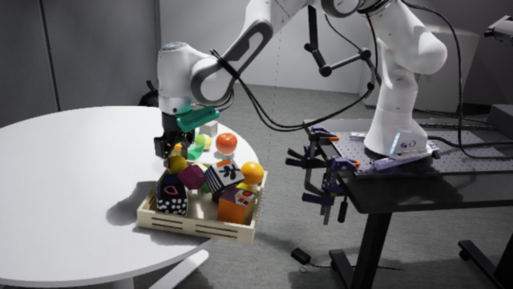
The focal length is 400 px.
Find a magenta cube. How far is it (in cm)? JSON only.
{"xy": [193, 172], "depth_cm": 111.1}
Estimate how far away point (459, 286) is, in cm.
192.7
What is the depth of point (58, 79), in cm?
209.1
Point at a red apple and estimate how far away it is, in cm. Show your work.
Position in the image: (228, 148)
Edge pixels: (215, 144), (237, 144)
Span in the image = 237 - 215 = 22 px
Real span: about 7.3 cm
Depth = focal length * real span / span in the image = 400 * 7.3 / 22 = 132.7 cm
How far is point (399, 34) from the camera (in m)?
1.100
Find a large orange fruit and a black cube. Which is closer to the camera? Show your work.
Large orange fruit: at (253, 177), depth: about 115.2 cm
Black cube: at (176, 199), depth: about 101.4 cm
Compare the depths: 101.4 < 115.2
Closer to the camera: black cube
